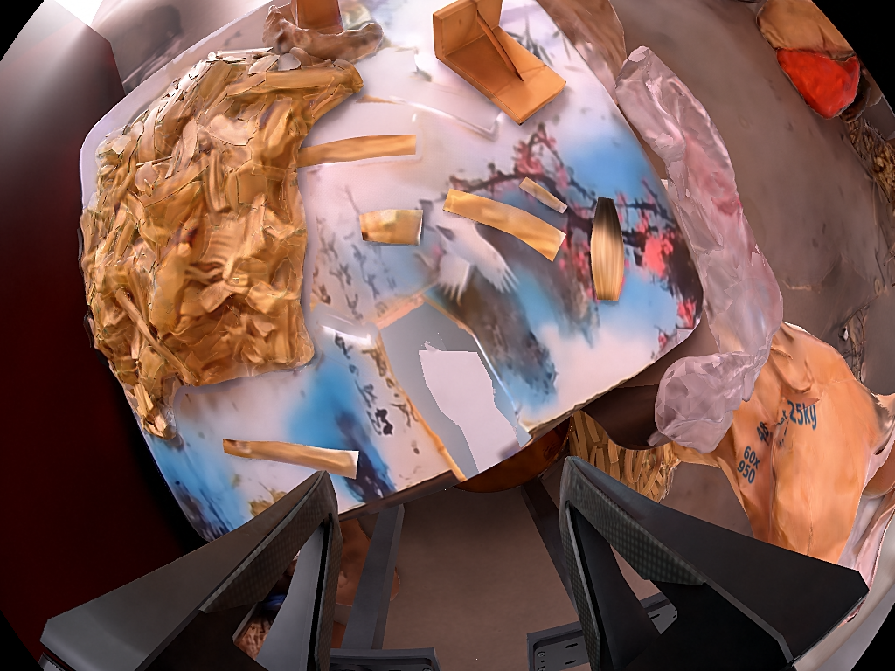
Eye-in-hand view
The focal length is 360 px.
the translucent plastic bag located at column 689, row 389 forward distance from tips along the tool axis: 15.4 centimetres
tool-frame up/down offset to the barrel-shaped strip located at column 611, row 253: 3.3 centimetres up
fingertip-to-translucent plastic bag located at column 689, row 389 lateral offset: 22.4 centimetres to the right
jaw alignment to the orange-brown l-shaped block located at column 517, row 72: 7.5 centimetres to the right, 19.5 centimetres up
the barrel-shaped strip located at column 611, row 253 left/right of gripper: right
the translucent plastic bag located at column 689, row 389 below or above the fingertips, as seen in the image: above
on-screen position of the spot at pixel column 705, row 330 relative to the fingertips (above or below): above
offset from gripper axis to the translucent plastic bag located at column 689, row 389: 22.4 centimetres to the right, 7.2 centimetres down
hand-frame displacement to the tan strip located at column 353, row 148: 7.0 centimetres to the left, 12.1 centimetres up, 25.2 centimetres forward
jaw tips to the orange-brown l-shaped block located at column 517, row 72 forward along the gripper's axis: 25.5 centimetres
